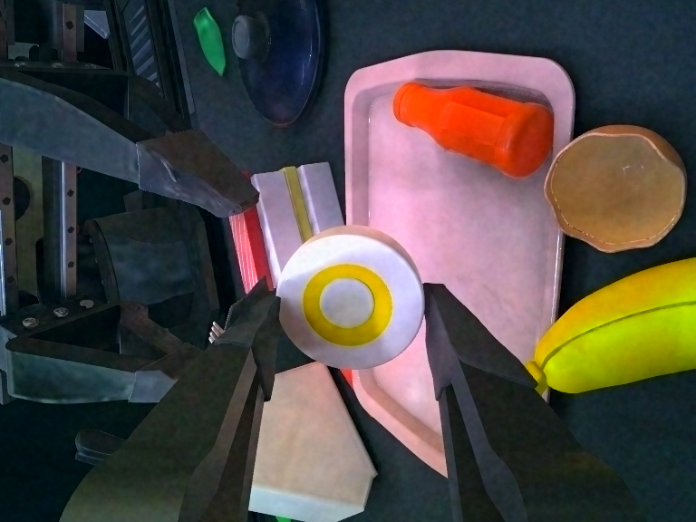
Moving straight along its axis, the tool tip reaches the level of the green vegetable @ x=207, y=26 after 37 cm.
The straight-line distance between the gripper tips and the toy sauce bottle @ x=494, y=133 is 10 cm.
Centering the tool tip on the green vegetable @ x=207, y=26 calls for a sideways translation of 12 cm to the left.
